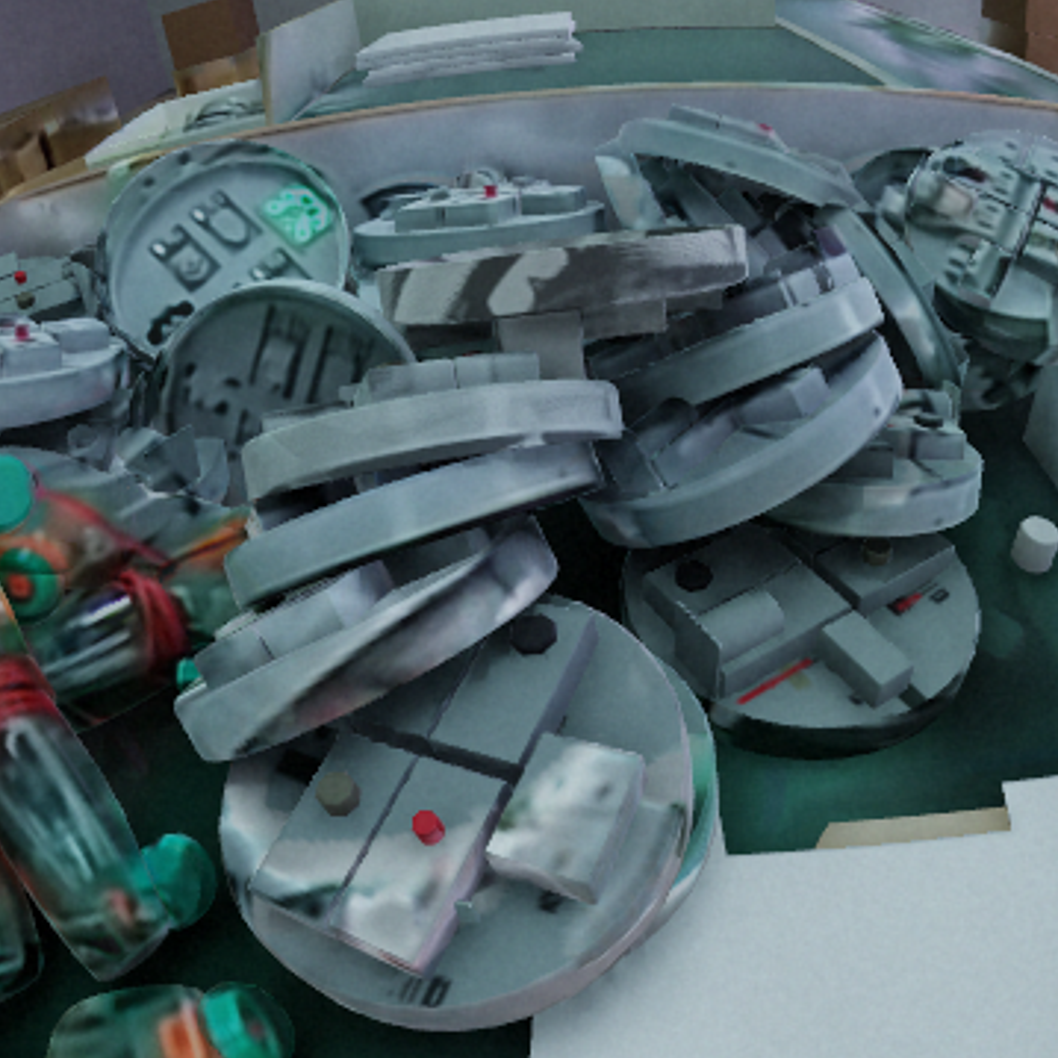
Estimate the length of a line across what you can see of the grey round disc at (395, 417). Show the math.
Actual size: about 9.6 cm
Endpoints: (247, 443), (606, 382)
Size in pixels = sqrt((606 - 247)^2 + (443 - 382)^2) = 364 px
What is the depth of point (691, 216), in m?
0.315
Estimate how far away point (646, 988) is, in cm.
17.9
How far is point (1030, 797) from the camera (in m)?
0.192
